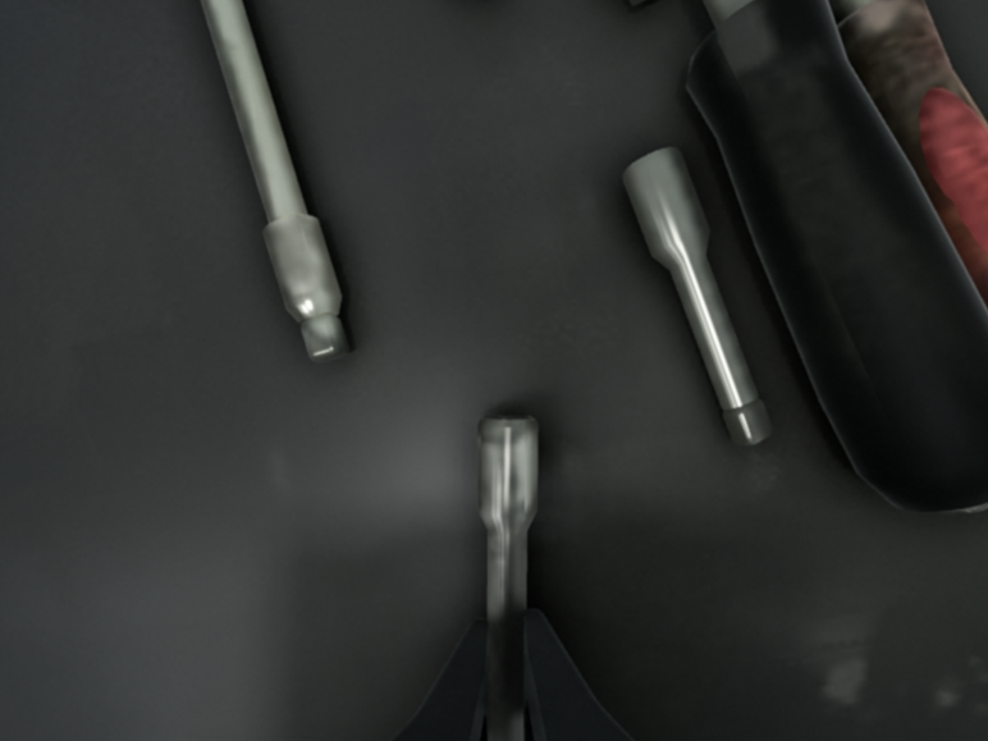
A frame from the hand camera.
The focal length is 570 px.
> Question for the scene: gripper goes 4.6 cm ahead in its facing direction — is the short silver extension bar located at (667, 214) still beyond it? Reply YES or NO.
NO
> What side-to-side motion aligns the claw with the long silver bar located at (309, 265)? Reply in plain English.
From here, 4 cm left.
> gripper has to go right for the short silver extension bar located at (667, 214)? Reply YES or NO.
YES
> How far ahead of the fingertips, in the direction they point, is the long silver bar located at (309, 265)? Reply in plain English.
Close to 2 cm.
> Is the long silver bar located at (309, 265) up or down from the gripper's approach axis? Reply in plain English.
Go up.
